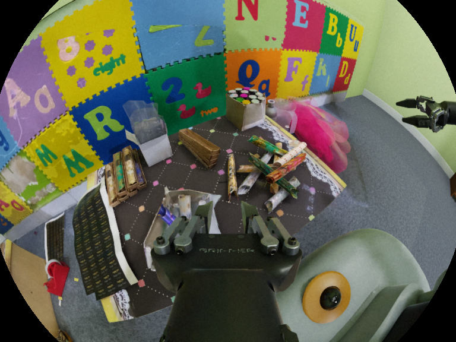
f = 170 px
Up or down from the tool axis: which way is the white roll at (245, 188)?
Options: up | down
down
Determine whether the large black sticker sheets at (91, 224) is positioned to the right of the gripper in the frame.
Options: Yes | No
No
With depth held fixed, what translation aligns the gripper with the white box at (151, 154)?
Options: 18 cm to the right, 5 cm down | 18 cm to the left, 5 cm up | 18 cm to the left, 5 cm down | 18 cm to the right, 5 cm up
18 cm to the left, 5 cm up
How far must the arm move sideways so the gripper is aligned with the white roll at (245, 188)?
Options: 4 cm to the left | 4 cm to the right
4 cm to the right
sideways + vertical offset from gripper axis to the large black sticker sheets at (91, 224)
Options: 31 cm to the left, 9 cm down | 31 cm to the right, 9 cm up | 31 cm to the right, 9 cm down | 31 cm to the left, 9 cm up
31 cm to the left, 9 cm down
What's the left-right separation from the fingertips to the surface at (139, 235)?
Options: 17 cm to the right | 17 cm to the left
17 cm to the left
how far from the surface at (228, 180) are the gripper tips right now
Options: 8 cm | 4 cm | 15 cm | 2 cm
15 cm
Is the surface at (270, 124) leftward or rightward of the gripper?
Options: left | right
right
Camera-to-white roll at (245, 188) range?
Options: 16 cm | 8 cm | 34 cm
34 cm
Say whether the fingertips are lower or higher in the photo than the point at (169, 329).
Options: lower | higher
higher
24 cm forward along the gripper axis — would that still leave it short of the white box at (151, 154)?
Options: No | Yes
No
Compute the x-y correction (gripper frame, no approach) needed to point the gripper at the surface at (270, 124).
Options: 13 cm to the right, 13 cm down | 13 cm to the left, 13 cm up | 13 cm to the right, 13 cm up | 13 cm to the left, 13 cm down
13 cm to the right, 13 cm up
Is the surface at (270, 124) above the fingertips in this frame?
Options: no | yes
yes
